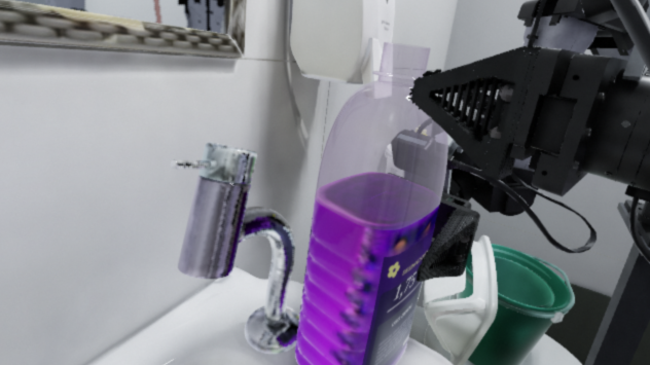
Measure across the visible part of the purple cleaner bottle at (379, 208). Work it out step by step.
Real size ≈ 10.3 cm
Endpoints: (314, 198), (435, 218)
Apparent size = √((435 − 314)² + (218 − 198)²) = 123 px
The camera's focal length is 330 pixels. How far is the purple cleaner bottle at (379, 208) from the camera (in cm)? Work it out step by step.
Depth = focal length × real size ÷ apparent size = 330 × 10.3 ÷ 123 = 27.6 cm
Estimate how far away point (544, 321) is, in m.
0.772
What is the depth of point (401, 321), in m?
0.286
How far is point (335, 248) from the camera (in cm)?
25.1
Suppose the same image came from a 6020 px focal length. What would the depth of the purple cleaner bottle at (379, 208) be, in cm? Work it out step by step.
Depth = focal length × real size ÷ apparent size = 6020 × 10.3 ÷ 123 = 504.1 cm
